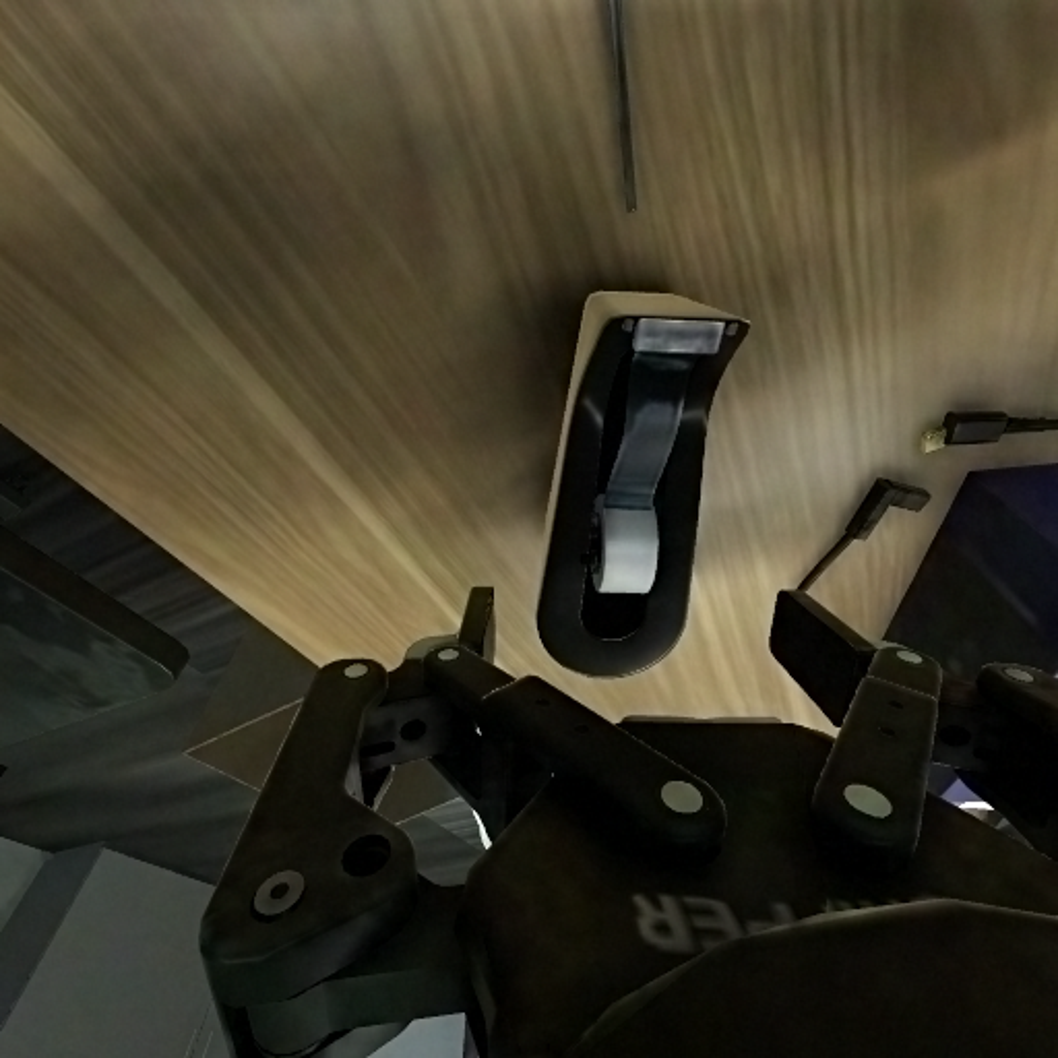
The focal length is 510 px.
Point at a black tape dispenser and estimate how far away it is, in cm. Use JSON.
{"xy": [643, 354], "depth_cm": 14.4}
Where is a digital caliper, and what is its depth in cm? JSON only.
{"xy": [623, 91], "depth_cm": 15.2}
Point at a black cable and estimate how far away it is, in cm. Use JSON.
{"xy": [887, 496], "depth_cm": 24.1}
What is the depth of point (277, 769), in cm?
7.9
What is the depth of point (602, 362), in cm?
15.3
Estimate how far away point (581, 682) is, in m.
0.36
